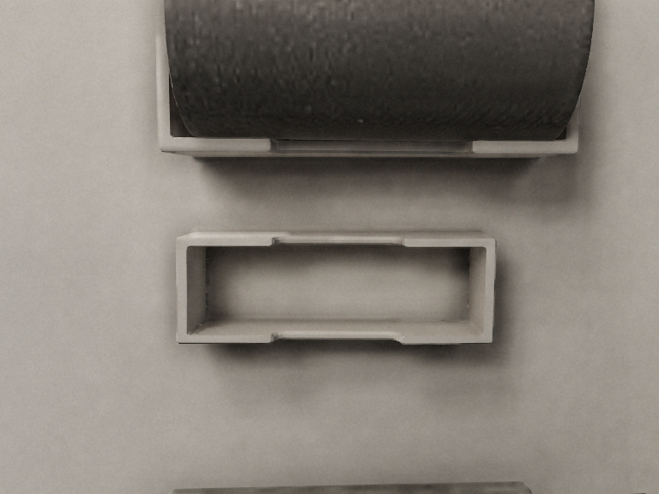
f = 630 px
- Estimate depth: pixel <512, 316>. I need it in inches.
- Roughly 4.7 inches from the viewpoint.
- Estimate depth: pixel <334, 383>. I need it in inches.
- Roughly 4.8 inches from the viewpoint.
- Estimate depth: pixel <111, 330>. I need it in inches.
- Roughly 4.8 inches from the viewpoint.
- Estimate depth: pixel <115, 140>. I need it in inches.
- Roughly 4.7 inches from the viewpoint.
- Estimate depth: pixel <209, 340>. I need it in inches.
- Roughly 4.3 inches from the viewpoint.
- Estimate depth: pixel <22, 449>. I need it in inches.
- Roughly 4.9 inches from the viewpoint.
